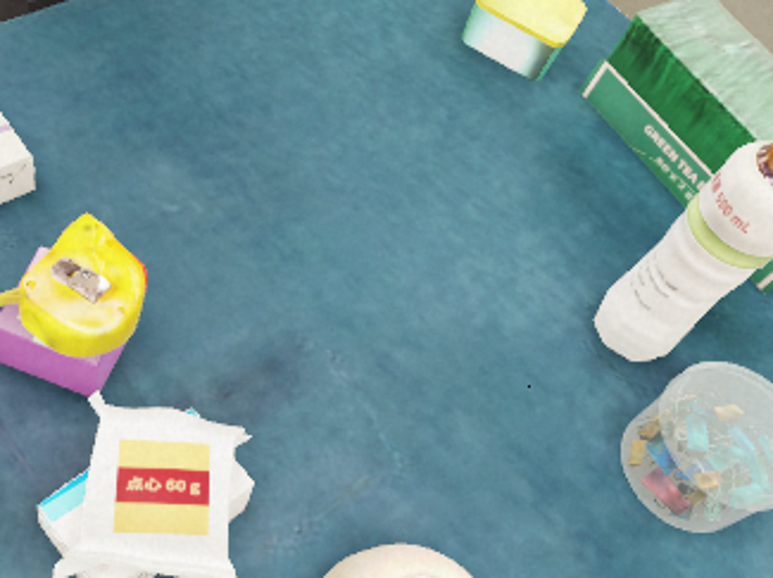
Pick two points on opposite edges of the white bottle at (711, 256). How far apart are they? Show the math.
Real span ≈ 5.7 cm
Edges: (676, 221), (739, 283)
Span in the image = sqrt((739 - 676)^2 + (283 - 221)^2) = 88 px
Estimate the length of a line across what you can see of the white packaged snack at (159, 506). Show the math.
Real span ≈ 9.0 cm
Edges: (147, 570), (178, 412)
Span in the image = sqrt((178 - 147)^2 + (570 - 412)^2) = 161 px
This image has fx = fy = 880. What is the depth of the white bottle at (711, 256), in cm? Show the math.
Depth = focal length * real span / span in the image = 880 * 5.7 / 88 = 57.0 cm
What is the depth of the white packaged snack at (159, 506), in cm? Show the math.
Depth = focal length * real span / span in the image = 880 * 9.0 / 161 = 49.2 cm
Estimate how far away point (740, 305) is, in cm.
72.1
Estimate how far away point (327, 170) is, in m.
0.70
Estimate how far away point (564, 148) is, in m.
0.78
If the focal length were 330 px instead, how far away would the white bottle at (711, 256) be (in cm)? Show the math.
Depth = focal length * real span / span in the image = 330 * 5.7 / 88 = 21.4 cm
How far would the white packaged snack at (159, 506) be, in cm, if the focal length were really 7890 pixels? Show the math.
Depth = focal length * real span / span in the image = 7890 * 9.0 / 161 = 441.1 cm
